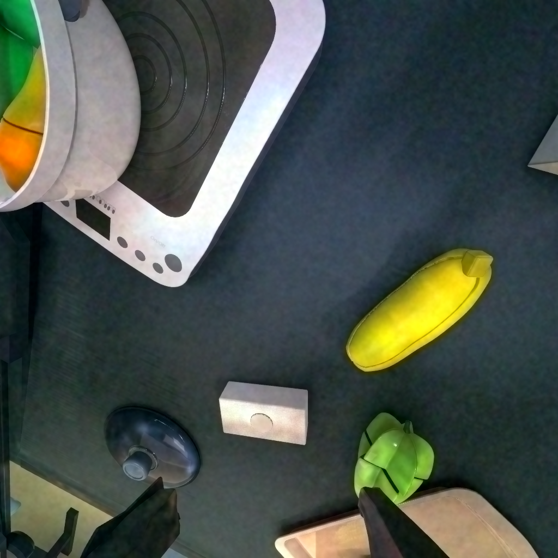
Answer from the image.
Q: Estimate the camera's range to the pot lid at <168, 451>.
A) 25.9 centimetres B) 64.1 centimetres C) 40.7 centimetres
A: A) 25.9 centimetres
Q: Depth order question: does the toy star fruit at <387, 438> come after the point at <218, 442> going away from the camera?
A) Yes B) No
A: B) No
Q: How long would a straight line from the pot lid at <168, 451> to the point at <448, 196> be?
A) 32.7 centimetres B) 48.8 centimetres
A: A) 32.7 centimetres
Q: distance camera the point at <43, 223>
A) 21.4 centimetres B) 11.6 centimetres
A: A) 21.4 centimetres
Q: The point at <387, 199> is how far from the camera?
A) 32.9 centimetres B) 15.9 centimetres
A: B) 15.9 centimetres
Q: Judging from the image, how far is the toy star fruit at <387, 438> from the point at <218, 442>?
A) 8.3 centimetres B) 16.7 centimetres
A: B) 16.7 centimetres
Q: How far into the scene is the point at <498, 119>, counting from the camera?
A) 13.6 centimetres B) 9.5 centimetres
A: A) 13.6 centimetres
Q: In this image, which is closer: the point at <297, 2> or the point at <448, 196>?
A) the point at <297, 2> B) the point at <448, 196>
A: A) the point at <297, 2>
